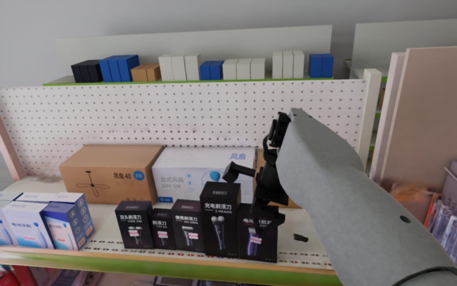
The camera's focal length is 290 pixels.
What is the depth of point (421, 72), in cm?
62.3
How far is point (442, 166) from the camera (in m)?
0.716
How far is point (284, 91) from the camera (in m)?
0.825
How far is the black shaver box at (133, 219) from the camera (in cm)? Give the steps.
True span: about 12.6 cm
Edge pixels: (133, 200), (135, 248)
Apparent span = sqrt((135 - 133)^2 + (248 - 200)^2) = 48 px
Depth = focal length * true span / apparent span = 290 * 12.6 / 48 = 76.1 cm
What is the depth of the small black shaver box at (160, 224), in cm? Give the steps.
True span: about 10.5 cm
Edge pixels: (158, 208), (165, 249)
Apparent span = sqrt((165 - 158)^2 + (249 - 208)^2) = 42 px
Depth = focal length * true span / apparent span = 290 * 10.5 / 42 = 72.5 cm
